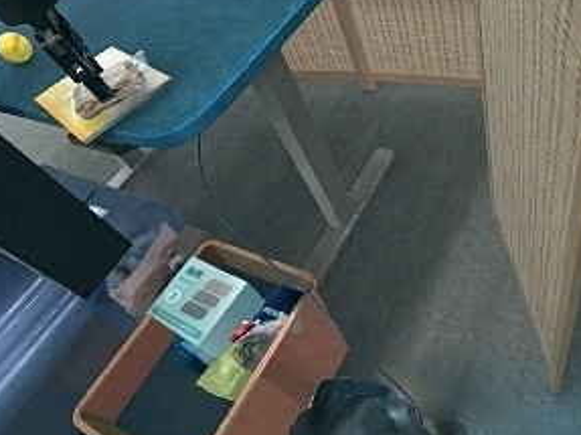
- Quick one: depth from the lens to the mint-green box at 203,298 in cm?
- 95.2 cm.
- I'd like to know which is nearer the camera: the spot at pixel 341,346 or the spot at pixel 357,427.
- The spot at pixel 357,427.
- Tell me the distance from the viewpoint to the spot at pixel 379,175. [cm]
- 141.0 cm.
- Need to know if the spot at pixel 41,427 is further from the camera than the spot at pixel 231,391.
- Yes.
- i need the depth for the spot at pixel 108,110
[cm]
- 70.5 cm.
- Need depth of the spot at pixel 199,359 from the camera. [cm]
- 99.1 cm.
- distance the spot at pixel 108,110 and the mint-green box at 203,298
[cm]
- 40.8 cm.
